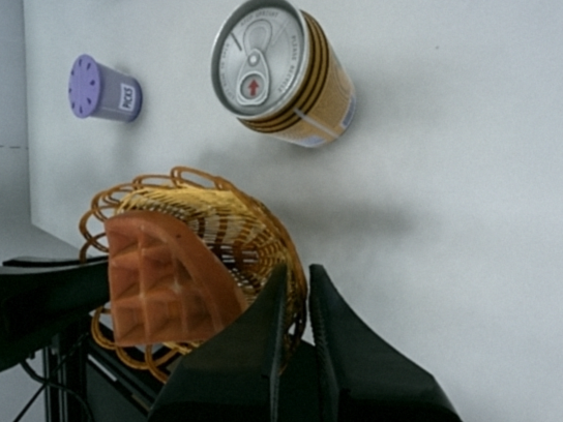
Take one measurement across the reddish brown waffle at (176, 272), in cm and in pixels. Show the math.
True span ≈ 6.8 cm
Endpoints: (171, 215), (182, 342)
Span in pixels = √((182 - 171)² + (342 - 215)²) = 127 px
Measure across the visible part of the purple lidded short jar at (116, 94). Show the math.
True span ≈ 6.3 cm
Endpoints: (112, 120), (121, 71)
Span in pixels = √((121 - 112)² + (120 - 71)²) = 50 px
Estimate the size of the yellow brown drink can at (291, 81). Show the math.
True span ≈ 10.0 cm
Endpoints: (220, 26), (349, 126)
Span in pixels = √((349 - 220)² + (126 - 26)²) = 163 px
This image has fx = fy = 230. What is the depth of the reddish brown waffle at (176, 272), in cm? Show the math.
Distance from the camera = focal length · true span / span in pixels = 230 · 6.8 / 127 = 12.3 cm
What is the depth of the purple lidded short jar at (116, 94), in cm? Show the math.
Distance from the camera = focal length · true span / span in pixels = 230 · 6.3 / 50 = 29.0 cm
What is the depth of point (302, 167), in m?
0.20
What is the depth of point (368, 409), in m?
0.04
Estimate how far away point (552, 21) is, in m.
0.13
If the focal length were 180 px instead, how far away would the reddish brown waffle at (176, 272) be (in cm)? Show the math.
Distance from the camera = focal length · true span / span in pixels = 180 · 6.8 / 127 = 9.6 cm
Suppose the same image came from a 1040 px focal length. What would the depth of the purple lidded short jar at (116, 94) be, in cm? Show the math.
Distance from the camera = focal length · true span / span in pixels = 1040 · 6.3 / 50 = 131.0 cm
